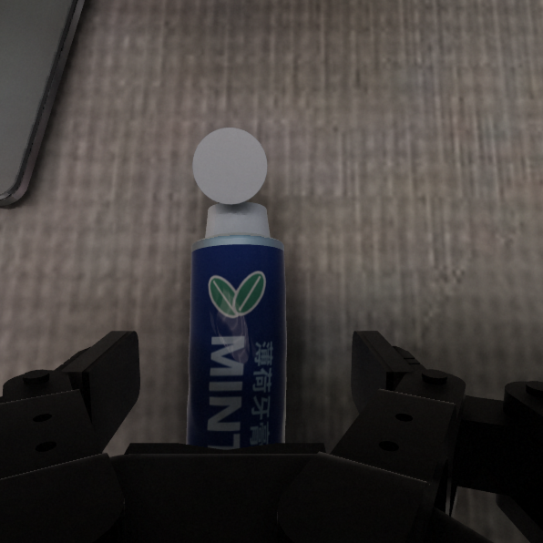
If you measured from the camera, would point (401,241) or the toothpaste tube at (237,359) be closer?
the toothpaste tube at (237,359)
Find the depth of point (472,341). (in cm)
about 19.2 cm
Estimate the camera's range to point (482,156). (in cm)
about 21.0 cm
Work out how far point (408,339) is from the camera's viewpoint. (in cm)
about 19.2 cm
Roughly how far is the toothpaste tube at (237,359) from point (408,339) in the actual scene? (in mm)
about 81 mm
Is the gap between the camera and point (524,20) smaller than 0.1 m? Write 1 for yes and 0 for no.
0
